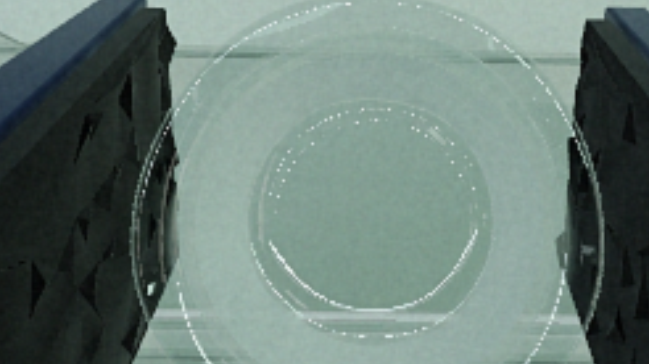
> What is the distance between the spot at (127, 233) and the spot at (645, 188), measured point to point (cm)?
3.8 centimeters.
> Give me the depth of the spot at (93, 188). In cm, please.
6.7 centimeters.
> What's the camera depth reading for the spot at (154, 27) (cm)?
8.2 centimeters.
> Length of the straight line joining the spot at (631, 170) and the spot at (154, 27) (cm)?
4.1 centimeters.
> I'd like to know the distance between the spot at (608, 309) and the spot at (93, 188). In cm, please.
3.9 centimeters.
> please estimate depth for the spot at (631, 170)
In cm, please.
6.7 centimeters.
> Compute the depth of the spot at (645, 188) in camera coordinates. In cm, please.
6.3 centimeters.
